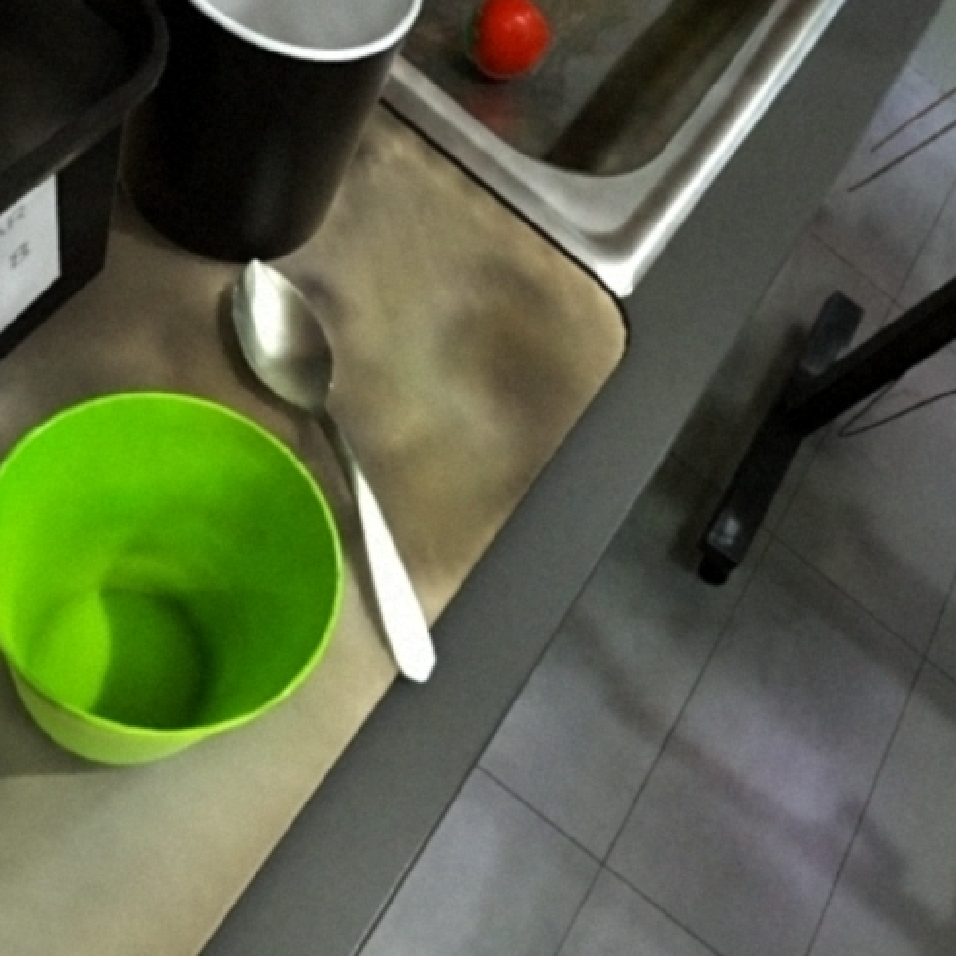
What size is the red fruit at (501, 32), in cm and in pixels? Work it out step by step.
Physical size ≈ 4.8 cm
Edge pixels: (474, 6), (532, 63)
Size in pixels = sqrt((532 - 474)^2 + (63 - 6)^2) = 81 px
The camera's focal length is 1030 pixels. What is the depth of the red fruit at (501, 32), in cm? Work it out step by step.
Distance = focal length * physical size / size in pixels = 1030 * 4.8 / 81 = 61.0 cm
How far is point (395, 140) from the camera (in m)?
0.423
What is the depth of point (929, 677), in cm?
156.6
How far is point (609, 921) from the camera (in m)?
1.275
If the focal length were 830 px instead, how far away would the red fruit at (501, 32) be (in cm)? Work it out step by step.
Distance = focal length * physical size / size in pixels = 830 * 4.8 / 81 = 49.2 cm
